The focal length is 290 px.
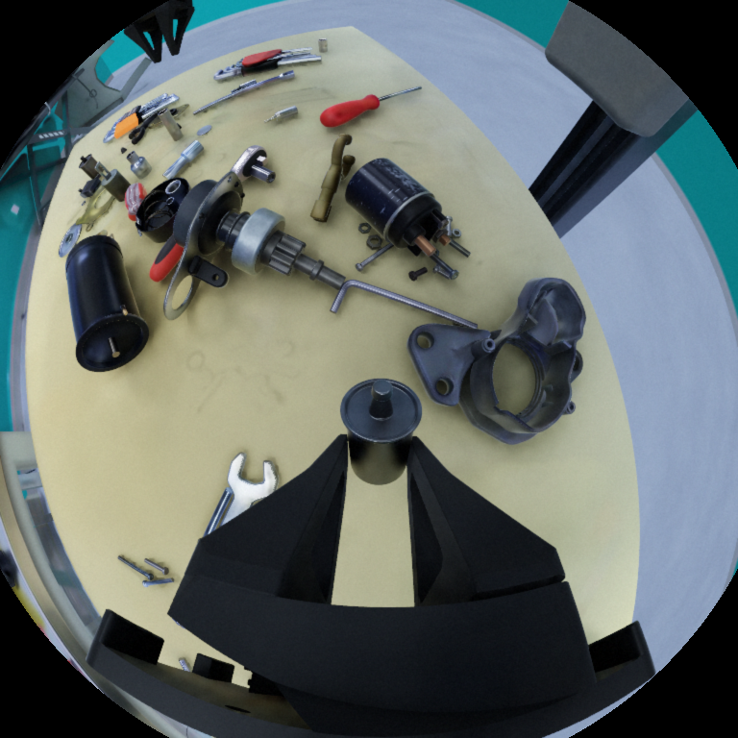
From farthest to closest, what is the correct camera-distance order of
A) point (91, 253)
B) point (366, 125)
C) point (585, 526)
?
point (366, 125), point (585, 526), point (91, 253)

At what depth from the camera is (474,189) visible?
0.223m

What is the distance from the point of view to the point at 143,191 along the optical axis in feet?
0.654

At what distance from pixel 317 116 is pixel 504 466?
39.0 cm

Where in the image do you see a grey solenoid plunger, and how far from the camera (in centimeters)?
(383, 454), 9.4 centimeters

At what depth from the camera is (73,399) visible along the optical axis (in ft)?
0.608

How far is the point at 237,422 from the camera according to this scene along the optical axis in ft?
0.625

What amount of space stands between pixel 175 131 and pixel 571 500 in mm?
581

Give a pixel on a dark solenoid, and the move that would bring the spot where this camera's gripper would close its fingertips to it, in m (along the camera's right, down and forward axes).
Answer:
(401, 196), offset (0.017, -0.144, 0.049)

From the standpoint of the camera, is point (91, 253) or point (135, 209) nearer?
point (91, 253)

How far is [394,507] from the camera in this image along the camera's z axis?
18.6cm

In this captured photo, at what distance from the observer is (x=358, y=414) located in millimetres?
95

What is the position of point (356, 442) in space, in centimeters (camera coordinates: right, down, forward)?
(-0.4, 2.5, 9.4)

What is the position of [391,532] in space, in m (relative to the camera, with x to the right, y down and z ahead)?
(0.016, 0.117, 0.184)

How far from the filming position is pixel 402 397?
100 millimetres

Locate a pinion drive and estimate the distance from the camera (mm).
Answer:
(202, 215), 142 mm

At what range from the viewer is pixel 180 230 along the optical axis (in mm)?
150

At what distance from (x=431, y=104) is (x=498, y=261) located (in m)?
0.238

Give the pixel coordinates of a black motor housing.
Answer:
(97, 296)

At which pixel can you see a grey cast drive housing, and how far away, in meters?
(539, 329), 0.187 meters

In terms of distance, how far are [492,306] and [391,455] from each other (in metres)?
0.163

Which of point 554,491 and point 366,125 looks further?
point 366,125
